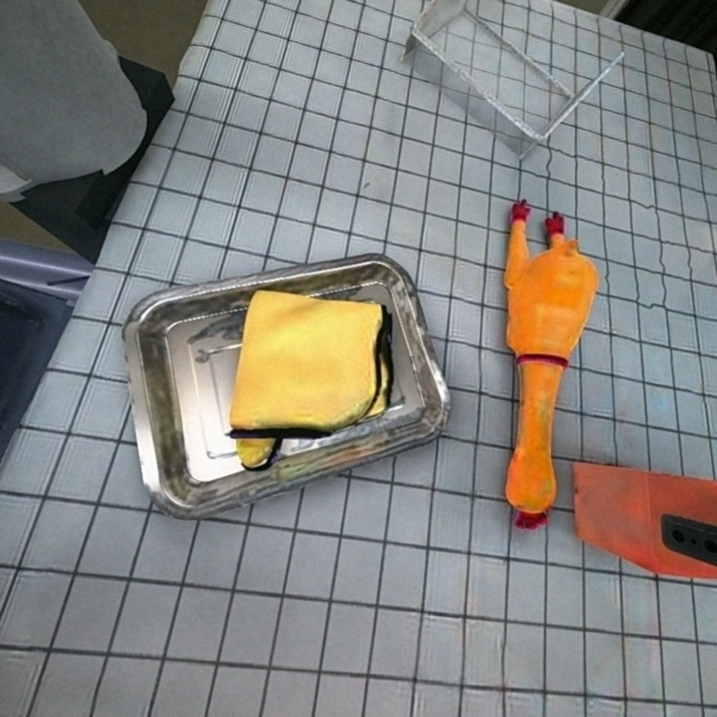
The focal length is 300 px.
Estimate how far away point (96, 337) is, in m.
0.260
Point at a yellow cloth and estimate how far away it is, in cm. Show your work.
Location: (307, 360)
Edge pixels: (236, 378), (391, 396)
Apparent size = √((391 - 236)² + (396 - 378)²) = 156 px
Real size ≈ 13.3 cm
Distance = focal length · real size / apparent size = 300 · 13.3 / 156 = 25.6 cm
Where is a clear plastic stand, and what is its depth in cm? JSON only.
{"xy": [509, 105], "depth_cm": 38.6}
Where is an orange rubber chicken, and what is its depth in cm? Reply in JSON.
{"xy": [545, 285], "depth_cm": 27.4}
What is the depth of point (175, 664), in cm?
22.0
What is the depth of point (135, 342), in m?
0.243
